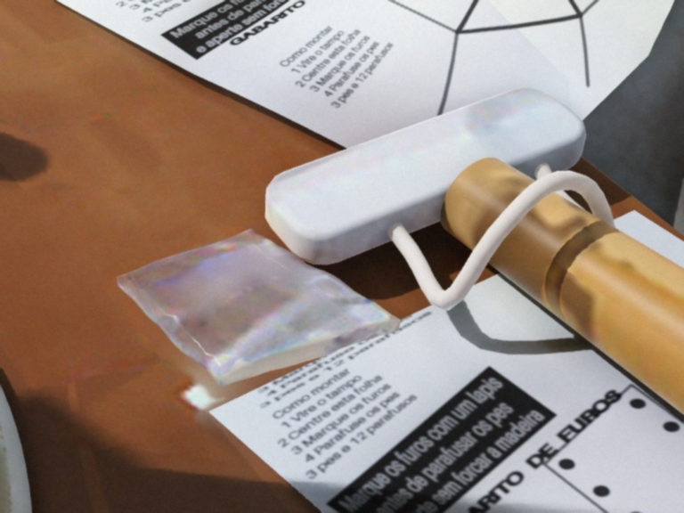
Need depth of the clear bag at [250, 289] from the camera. 47 cm
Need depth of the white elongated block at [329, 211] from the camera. 48 cm
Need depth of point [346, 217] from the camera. 48 cm
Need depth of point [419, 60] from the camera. 57 cm
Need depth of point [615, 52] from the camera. 53 cm
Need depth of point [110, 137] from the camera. 56 cm
